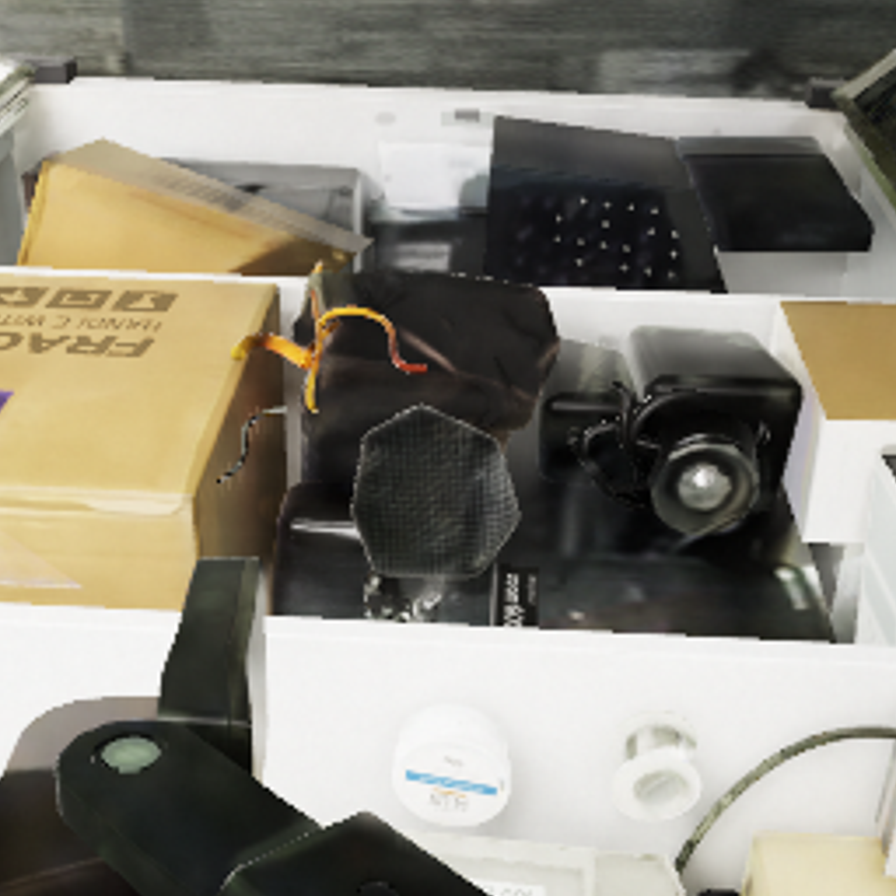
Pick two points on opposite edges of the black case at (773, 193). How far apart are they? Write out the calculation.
True span ~ 11.1 cm
Edge pixels: (773, 137), (773, 251)
Span in pixels = 251 - 137 = 114 px
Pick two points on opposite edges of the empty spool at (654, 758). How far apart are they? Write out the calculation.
True span ~ 5.2 cm
Edge pixels: (651, 710), (658, 818)
Span in pixels = sqrt((658 - 651)**2 + (818 - 710)**2) = 108 px
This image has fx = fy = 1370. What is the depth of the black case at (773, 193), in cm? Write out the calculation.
Distance from the camera = focal length * true span / span in pixels = 1370 * 11.1 / 114 = 133.4 cm
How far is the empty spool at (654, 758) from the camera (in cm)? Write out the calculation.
Distance from the camera = focal length * true span / span in pixels = 1370 * 5.2 / 108 = 66.0 cm
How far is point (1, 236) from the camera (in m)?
1.435
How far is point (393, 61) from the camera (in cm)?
156.7
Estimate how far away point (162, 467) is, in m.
0.803
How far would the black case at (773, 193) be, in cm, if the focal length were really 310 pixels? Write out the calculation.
Distance from the camera = focal length * true span / span in pixels = 310 * 11.1 / 114 = 30.2 cm
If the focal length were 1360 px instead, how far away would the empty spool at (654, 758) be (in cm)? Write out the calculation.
Distance from the camera = focal length * true span / span in pixels = 1360 * 5.2 / 108 = 65.5 cm
